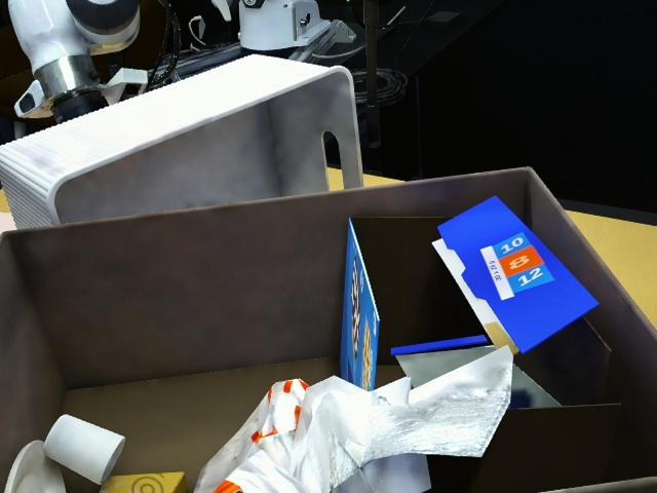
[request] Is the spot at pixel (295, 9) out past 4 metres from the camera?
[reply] Nope.
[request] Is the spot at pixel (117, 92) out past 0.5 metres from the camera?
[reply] Yep.
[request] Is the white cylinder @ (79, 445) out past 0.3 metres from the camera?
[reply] Yep.
